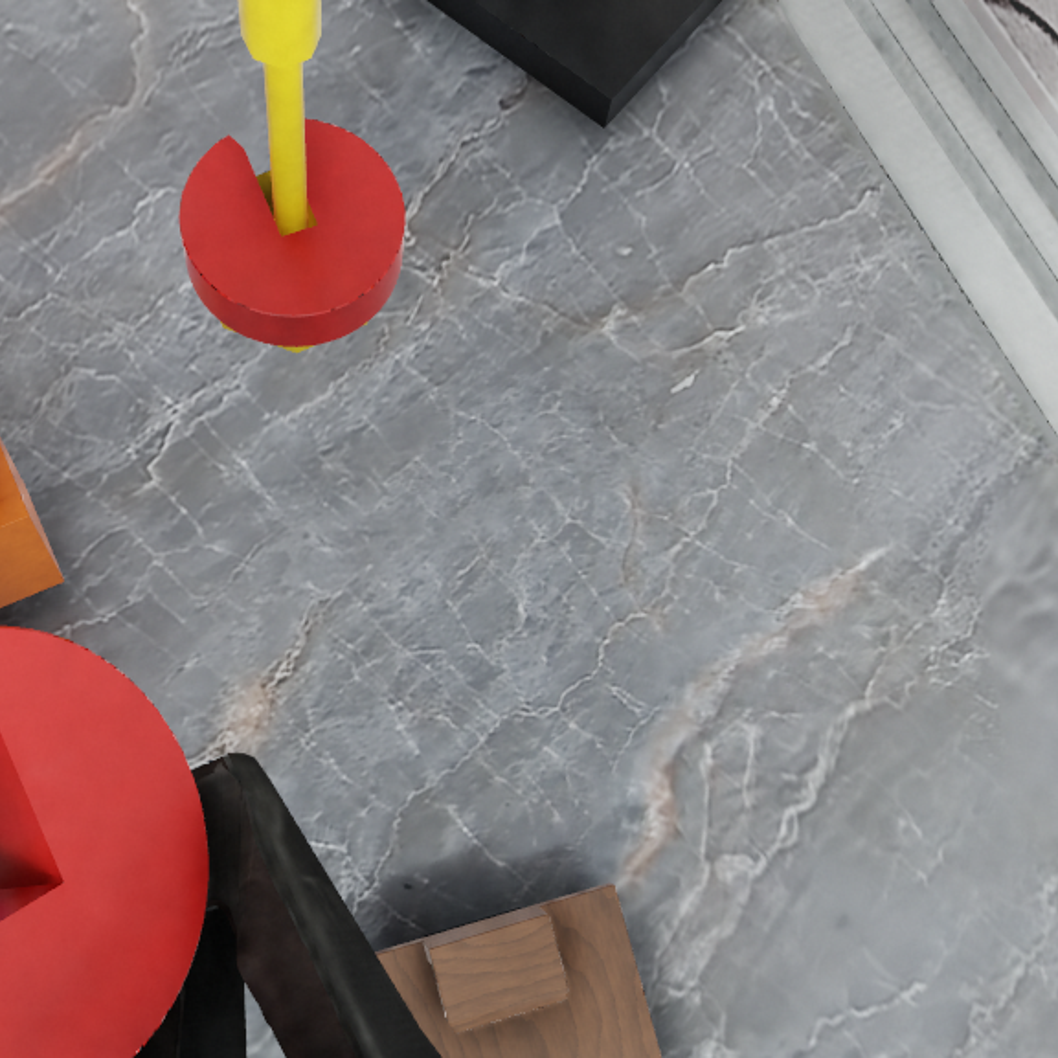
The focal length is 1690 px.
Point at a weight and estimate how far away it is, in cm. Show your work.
Pixel: (283, 307)
Endpoints: (185, 258), (405, 211)
Span in pixels = √((405 − 185)² + (258 − 211)²) = 225 px
Actual span ≈ 4.4 cm
Depth = focal length × actual span / span in pixels = 1690 × 4.4 / 225 = 33.0 cm
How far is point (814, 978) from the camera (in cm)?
44.2
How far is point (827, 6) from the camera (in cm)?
56.5
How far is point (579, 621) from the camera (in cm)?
47.0
